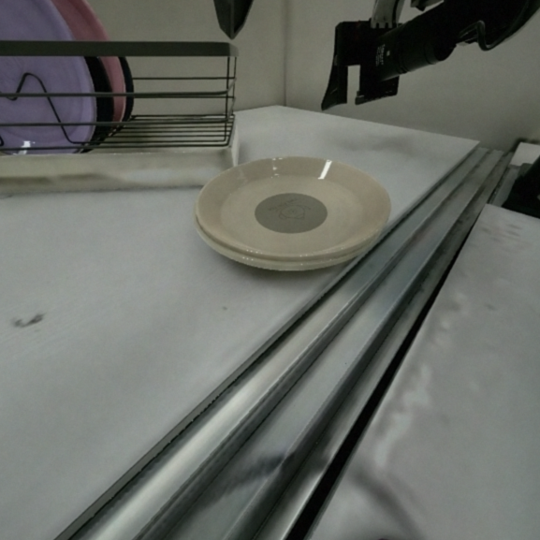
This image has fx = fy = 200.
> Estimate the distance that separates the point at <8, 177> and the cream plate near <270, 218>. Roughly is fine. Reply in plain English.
The straight-line distance between the point at <8, 177> and the cream plate near <270, 218> is 37 centimetres.
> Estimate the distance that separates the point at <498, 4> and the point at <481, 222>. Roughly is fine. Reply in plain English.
The straight-line distance between the point at <498, 4> and the point at <481, 222> is 23 centimetres.
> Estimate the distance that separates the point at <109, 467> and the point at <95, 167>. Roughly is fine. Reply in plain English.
The straight-line distance between the point at <109, 467> and the point at <95, 167> is 35 centimetres.
